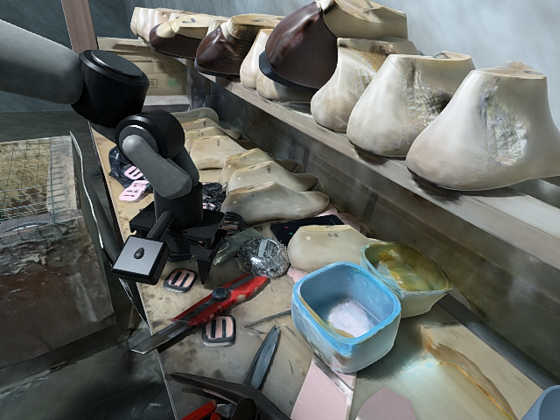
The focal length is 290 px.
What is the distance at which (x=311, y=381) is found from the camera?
1.053 ft

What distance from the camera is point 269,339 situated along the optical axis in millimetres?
351

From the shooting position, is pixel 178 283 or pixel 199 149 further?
pixel 199 149

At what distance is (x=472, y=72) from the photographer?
0.566 ft

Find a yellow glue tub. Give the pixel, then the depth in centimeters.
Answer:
(403,262), 45.9 centimeters

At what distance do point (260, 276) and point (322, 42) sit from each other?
31.2cm

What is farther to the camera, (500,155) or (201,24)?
(201,24)

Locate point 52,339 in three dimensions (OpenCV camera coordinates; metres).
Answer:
(-0.565, 0.321, 0.713)

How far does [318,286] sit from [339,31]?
0.956 ft

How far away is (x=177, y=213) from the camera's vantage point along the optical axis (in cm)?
33.2

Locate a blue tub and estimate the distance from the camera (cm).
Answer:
(357, 326), 38.5 cm

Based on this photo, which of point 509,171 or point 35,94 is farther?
point 35,94

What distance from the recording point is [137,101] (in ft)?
0.98

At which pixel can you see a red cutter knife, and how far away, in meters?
(247, 282), 0.416 meters

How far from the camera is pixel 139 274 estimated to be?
0.27 metres

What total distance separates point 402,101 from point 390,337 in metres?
0.25

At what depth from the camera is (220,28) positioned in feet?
1.24

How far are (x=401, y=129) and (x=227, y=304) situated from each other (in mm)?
297

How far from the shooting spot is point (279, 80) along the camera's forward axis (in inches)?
11.88

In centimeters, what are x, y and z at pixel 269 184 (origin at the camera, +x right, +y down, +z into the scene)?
(-1.9, -4.8, 53.7)
